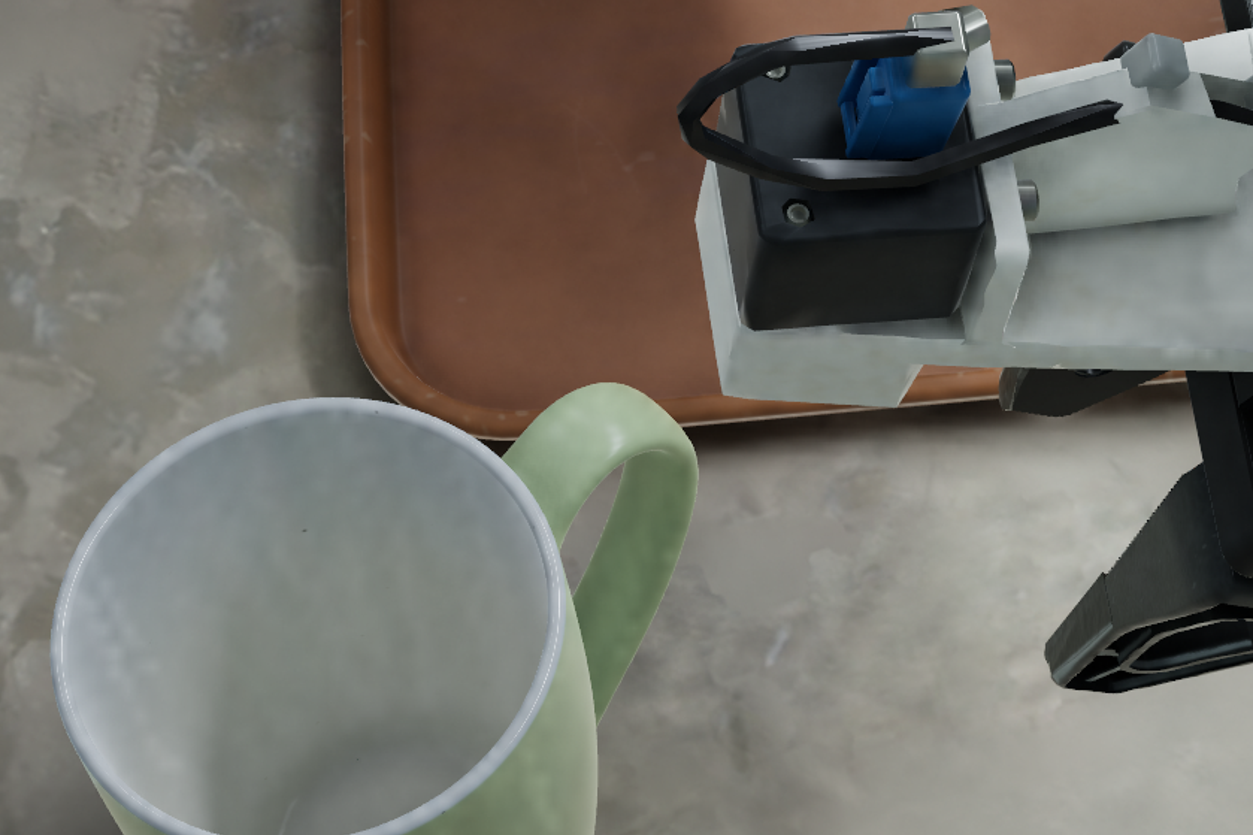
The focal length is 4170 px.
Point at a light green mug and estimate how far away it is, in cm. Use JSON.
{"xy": [426, 744], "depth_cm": 77.0}
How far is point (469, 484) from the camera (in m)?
0.70
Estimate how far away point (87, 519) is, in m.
0.81
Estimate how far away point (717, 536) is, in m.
0.80
